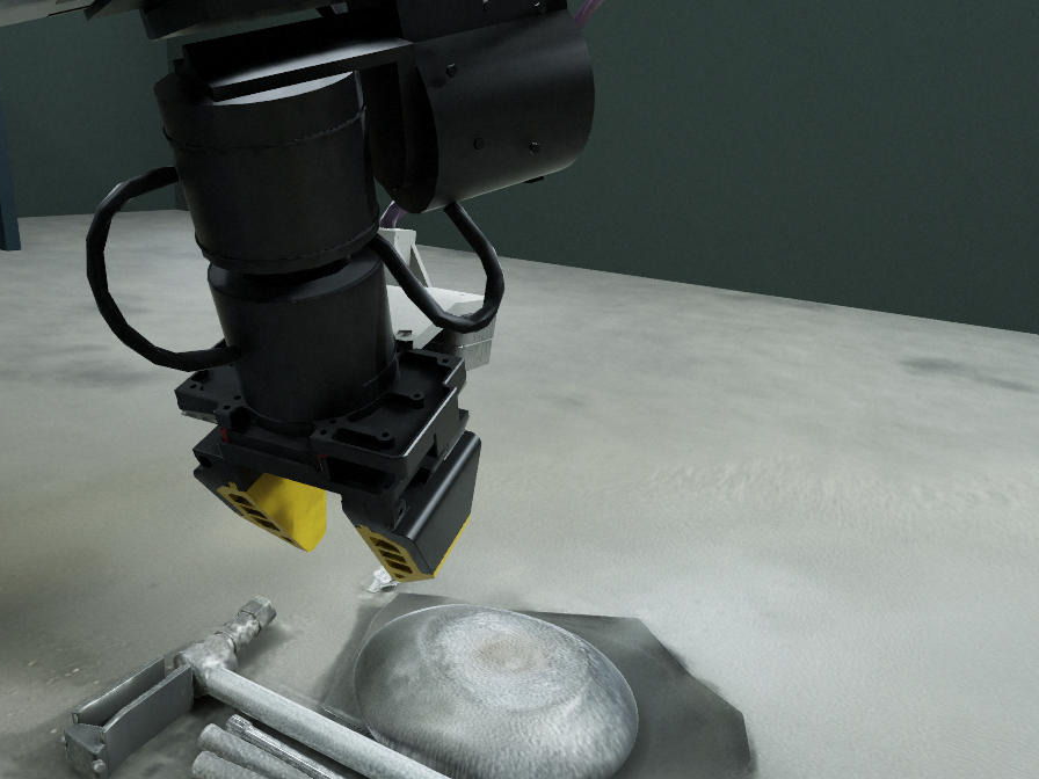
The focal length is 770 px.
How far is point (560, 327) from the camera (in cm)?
199.2
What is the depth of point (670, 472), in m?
1.136
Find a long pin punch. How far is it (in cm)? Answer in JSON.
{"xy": [315, 769], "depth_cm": 54.7}
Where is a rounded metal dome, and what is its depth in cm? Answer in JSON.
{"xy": [549, 743], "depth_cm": 54.5}
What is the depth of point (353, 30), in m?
0.220
